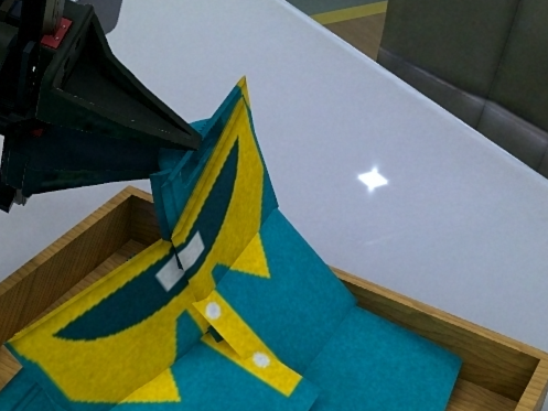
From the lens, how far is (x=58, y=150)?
53.0 centimetres

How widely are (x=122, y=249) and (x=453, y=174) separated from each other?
0.27m

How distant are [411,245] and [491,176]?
121 millimetres

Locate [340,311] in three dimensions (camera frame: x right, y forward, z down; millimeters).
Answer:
(37, 598, 60)

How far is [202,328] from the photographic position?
537mm

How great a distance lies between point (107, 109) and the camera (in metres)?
0.51

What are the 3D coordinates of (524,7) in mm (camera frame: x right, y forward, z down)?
(252, 1072, -200)

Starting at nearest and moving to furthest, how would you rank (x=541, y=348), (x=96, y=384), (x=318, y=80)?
(x=96, y=384) → (x=541, y=348) → (x=318, y=80)

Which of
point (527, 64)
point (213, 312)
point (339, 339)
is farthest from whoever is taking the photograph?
point (527, 64)

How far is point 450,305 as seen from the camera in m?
0.67

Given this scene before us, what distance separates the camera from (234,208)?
0.55 m

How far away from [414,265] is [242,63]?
30.0 centimetres

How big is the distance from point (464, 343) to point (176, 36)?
468 mm

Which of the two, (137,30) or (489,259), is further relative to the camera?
(137,30)

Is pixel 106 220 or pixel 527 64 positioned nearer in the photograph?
pixel 106 220

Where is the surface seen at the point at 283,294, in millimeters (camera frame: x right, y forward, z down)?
(5, 573, 48)

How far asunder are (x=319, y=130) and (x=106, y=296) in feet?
1.22

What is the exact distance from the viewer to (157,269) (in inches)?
20.29

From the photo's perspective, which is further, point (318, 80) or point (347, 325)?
point (318, 80)

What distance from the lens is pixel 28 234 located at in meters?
0.69

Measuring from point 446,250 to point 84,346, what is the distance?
306mm

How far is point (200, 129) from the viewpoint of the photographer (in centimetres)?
53.6

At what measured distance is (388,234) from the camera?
2.389 feet
